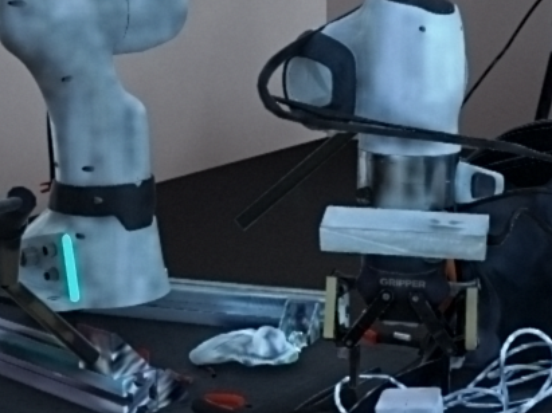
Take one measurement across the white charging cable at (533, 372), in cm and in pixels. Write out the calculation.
Physical size ≈ 6.2 cm
Edges: (517, 331), (543, 398)
Size in the image = √((543 - 517)² + (398 - 331)²) = 72 px
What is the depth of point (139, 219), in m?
1.40
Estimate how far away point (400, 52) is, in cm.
98.2
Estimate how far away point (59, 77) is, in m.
1.32
